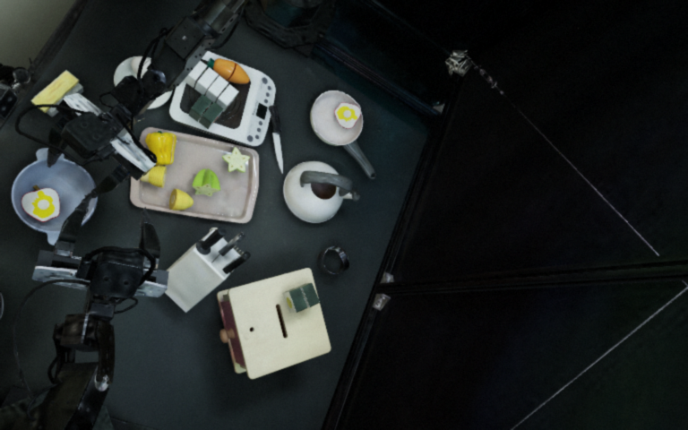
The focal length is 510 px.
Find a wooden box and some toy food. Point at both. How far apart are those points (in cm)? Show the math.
Wooden box: at (253, 352), depth ≈ 83.6 cm
Toy food: at (48, 199), depth ≈ 83.0 cm
Offset across the image ≈ 41.2 cm
Depth offset = 83.6 - 83.0 = 0.6 cm
Distance = sqrt(offset across the image^2 + depth offset^2) = sqrt(41.2^2 + 0.6^2) = 41.2 cm
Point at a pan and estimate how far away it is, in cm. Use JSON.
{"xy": [327, 117], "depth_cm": 108.7}
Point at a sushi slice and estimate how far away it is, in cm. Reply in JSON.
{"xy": [194, 113], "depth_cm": 91.2}
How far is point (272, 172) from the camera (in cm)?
102.2
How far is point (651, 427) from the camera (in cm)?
46.9
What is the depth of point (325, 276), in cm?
103.1
